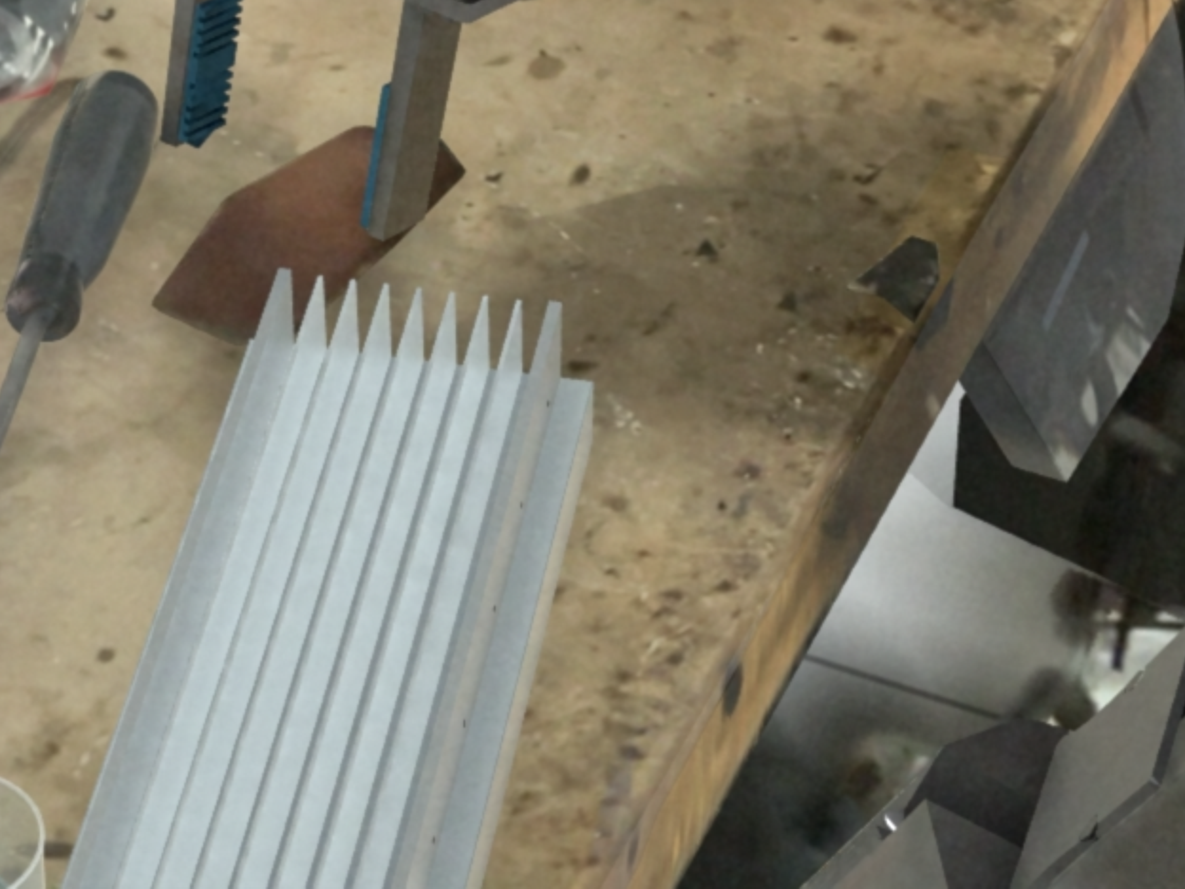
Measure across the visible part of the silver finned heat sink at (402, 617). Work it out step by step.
Actual size ≈ 10.2 cm
Endpoints: (172, 560), (539, 652)
Size in pixels = √((539 − 172)² + (652 − 560)²) = 378 px
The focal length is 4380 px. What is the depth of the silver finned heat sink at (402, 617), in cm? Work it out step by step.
Distance = focal length × actual size / size in pixels = 4380 × 10.2 / 378 = 118.2 cm
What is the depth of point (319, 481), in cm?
121.3
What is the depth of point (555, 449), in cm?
122.0
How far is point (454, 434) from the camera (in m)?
1.198
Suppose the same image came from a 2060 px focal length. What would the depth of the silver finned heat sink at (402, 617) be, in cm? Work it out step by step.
Distance = focal length × actual size / size in pixels = 2060 × 10.2 / 378 = 55.6 cm
